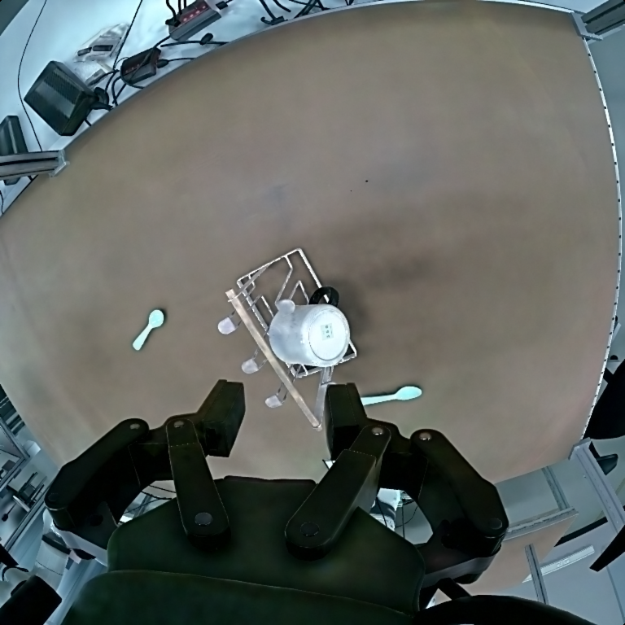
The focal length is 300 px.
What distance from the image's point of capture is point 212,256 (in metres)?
0.535

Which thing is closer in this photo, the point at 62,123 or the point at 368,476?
the point at 368,476

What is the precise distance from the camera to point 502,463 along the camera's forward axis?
2.178 feet

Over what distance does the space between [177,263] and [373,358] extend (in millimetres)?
426

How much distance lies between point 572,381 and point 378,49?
0.818m

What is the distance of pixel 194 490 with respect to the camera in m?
0.069

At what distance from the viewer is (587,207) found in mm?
392

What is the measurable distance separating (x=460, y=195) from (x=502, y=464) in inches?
28.49

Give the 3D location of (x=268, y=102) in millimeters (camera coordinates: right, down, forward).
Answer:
(-72, -346, 413)

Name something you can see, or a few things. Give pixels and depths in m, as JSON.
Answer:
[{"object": "bag", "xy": [111, 45], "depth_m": 0.366}, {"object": "power supply", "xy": [60, 96], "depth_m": 0.388}, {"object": "blue spoon", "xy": [409, 393], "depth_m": 0.594}, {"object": "white cup rack", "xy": [290, 308], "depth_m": 0.381}]

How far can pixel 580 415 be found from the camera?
0.574 metres

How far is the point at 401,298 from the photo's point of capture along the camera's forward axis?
52.1 centimetres

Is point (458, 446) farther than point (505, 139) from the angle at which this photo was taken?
Yes

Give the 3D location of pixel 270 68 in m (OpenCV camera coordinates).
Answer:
(-0.070, -0.405, 0.388)

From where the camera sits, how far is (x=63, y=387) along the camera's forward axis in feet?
2.588

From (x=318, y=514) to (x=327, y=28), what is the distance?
59.3 centimetres

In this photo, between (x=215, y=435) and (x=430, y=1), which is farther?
(x=430, y=1)

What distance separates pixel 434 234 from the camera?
0.469m
